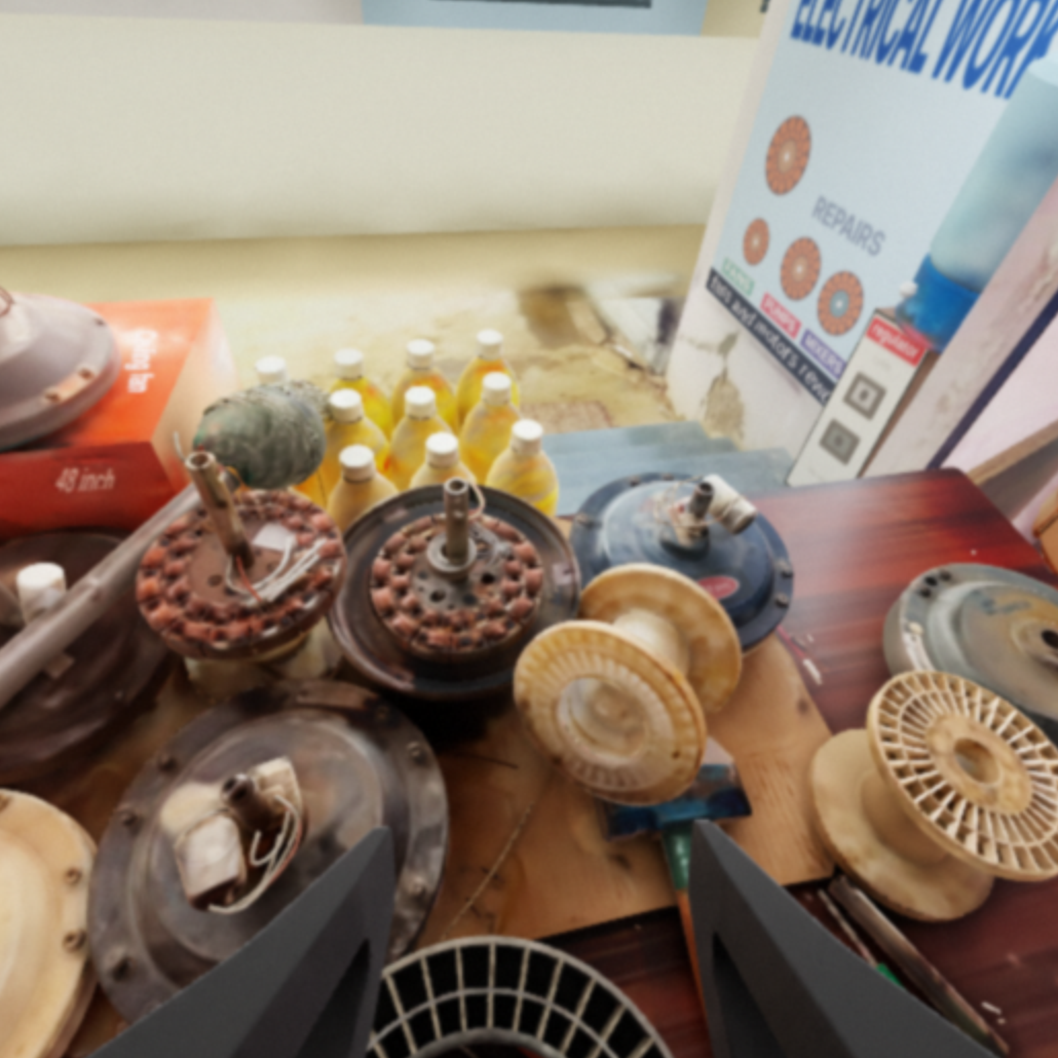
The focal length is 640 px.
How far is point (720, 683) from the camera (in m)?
0.431
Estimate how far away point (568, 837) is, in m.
0.422
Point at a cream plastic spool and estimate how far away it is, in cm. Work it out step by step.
Position in the image: (605, 687)
Opposite edges: (556, 768), (720, 604)
Apparent size = sqrt((720 - 556)^2 + (768 - 604)^2) = 232 px
Physical size: about 15.0 cm
Distance from the camera = focal length * physical size / apparent size = 640 * 15.0 / 232 = 41.4 cm
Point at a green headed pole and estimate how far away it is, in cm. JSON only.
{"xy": [48, 641], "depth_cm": 39.4}
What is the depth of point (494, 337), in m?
0.712
